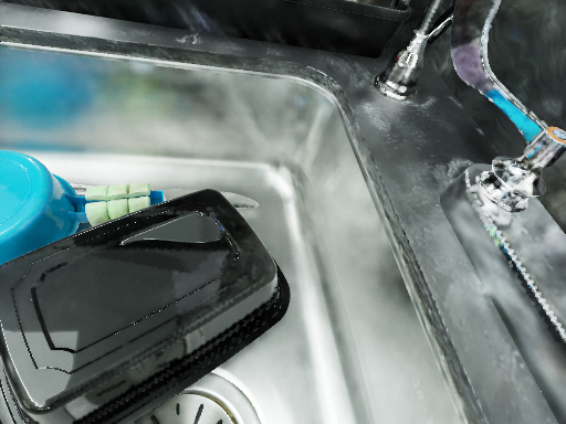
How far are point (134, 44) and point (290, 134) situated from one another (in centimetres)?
16.3

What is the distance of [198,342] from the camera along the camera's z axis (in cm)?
24.8

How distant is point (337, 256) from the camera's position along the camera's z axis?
0.298 metres

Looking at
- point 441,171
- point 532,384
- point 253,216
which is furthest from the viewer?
point 253,216

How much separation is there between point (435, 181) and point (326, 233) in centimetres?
11.7

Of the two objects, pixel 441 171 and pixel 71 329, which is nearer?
pixel 71 329

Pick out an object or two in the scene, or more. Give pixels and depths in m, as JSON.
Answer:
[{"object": "faucet handle", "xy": [474, 23], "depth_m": 0.197}]

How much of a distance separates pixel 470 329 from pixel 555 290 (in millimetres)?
44

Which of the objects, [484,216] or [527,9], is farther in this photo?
[527,9]

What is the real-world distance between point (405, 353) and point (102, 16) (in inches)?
13.28

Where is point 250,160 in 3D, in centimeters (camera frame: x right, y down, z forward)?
(-3.7, -5.9, 39.0)

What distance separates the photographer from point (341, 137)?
0.299 meters

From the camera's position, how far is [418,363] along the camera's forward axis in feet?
0.626

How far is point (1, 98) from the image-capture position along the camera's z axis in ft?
0.962

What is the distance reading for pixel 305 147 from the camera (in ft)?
1.178

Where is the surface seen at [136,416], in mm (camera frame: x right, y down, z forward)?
(-102, 142, 236)

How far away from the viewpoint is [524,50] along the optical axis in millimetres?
254

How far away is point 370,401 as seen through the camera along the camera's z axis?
0.238 m
